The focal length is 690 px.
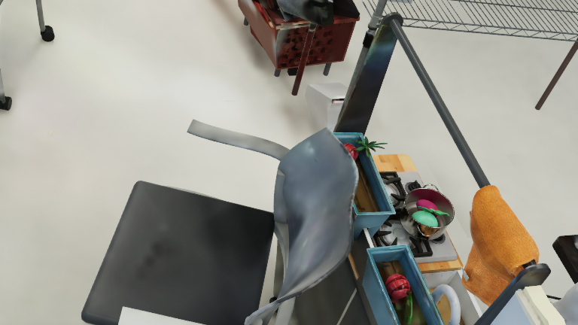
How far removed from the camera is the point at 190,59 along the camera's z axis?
297.7 centimetres

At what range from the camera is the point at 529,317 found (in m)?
1.078

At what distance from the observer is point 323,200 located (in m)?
1.629

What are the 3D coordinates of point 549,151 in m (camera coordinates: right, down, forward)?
(1.164, -0.049, 3.064)

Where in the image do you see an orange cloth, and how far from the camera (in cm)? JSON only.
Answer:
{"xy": [490, 262], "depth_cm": 114.3}

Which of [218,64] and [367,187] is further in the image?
[218,64]

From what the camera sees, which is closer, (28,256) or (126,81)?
(28,256)

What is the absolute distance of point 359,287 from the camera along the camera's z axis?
1.647m

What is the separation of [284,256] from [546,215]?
142.3 cm

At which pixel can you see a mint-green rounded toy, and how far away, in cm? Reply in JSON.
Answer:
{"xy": [432, 220], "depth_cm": 168.7}

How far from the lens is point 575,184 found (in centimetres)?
294.4

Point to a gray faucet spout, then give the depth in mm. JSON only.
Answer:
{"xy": [456, 321], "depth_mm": 1374}

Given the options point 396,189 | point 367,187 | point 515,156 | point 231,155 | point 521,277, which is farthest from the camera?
point 515,156

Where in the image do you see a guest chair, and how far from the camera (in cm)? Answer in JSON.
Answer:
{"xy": [150, 280], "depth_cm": 166.2}

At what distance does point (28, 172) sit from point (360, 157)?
125.7cm

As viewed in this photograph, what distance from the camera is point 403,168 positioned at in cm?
193.9

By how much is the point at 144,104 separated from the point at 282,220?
1.099 metres

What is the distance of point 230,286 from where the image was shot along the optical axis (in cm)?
169.6

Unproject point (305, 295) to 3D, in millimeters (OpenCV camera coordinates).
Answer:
(51, 397, 2052)

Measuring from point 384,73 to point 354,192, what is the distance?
31.6 cm

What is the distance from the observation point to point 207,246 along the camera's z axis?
5.790 ft
